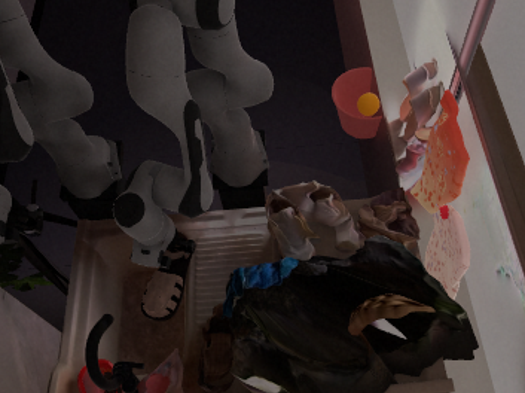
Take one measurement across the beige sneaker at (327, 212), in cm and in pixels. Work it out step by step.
Actual size ≈ 24.2 cm
Endpoints: (299, 184), (359, 244)
Size in the image = √((359 - 299)² + (244 - 184)²) = 85 px
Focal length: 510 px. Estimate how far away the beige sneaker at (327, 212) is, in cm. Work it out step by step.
Distance from the camera = focal length × actual size / size in the image = 510 × 24.2 / 85 = 145.2 cm
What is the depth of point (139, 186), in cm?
107.1
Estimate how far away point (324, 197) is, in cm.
144.5
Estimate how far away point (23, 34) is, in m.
1.160
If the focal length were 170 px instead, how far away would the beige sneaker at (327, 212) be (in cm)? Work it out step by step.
Distance from the camera = focal length × actual size / size in the image = 170 × 24.2 / 85 = 48.4 cm
